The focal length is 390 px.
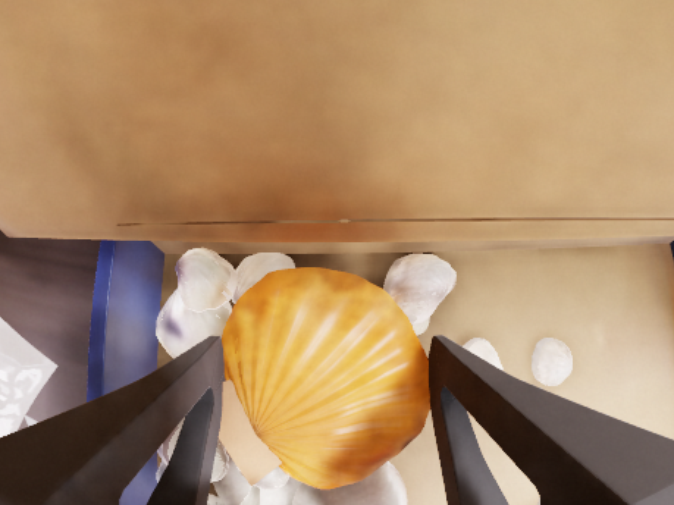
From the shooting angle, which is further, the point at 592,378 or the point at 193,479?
the point at 592,378

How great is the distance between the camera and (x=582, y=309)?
145 millimetres

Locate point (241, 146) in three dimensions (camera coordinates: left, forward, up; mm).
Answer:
(17, 64, 19)

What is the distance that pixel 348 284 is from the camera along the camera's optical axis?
0.107 m

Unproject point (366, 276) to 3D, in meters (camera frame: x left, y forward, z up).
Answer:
(-0.011, 0.144, -0.009)

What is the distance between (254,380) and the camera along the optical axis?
0.096 meters

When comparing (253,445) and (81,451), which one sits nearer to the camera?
(81,451)

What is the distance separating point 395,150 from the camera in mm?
67

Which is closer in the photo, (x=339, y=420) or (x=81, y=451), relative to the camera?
(x=81, y=451)

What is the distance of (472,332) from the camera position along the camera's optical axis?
0.460 ft

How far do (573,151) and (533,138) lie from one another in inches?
0.50

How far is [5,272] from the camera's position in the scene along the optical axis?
13.6cm

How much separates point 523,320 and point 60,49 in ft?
0.542

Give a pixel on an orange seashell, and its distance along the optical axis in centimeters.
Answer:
[356,376], 9.8 centimeters

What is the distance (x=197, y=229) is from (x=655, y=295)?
20.6cm

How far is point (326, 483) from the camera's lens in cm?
9.3

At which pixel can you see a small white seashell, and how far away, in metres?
[545,355], 0.133 metres

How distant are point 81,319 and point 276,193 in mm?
118

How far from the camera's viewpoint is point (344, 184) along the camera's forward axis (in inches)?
2.93
